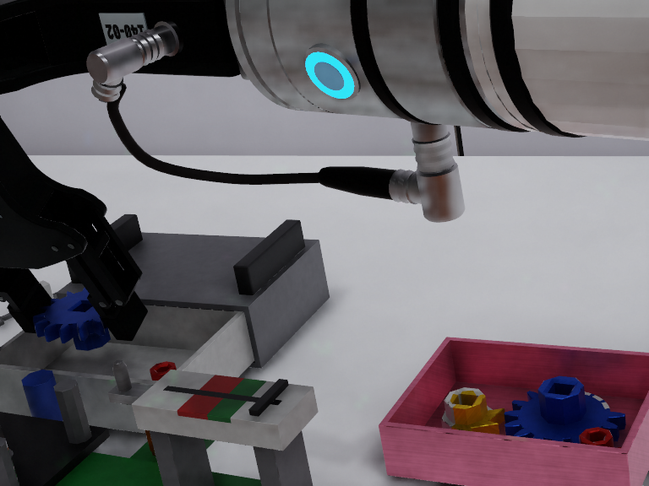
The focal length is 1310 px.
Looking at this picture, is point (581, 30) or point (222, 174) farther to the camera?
point (222, 174)

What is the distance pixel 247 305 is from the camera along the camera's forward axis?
621mm

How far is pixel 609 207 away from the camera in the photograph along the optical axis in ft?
2.44

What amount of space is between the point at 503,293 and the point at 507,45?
415mm

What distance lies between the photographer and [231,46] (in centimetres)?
32.5

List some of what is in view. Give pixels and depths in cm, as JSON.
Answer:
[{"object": "gear", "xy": [59, 315], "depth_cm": 61.4}]

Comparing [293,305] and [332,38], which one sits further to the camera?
[293,305]

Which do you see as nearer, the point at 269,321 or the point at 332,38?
the point at 332,38

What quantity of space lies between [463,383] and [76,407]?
17.5 centimetres

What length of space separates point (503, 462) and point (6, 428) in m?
0.20

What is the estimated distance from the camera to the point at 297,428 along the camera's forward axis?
0.42 metres

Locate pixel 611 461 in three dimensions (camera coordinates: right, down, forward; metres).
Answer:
(0.105, 0.080, 0.478)

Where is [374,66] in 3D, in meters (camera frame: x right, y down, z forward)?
(0.011, -0.039, 0.288)

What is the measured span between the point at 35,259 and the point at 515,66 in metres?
0.35

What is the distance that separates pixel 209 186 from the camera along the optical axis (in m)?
0.89

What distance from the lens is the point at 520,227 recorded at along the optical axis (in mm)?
739

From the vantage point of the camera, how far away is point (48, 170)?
0.98 metres

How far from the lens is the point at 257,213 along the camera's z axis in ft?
2.71
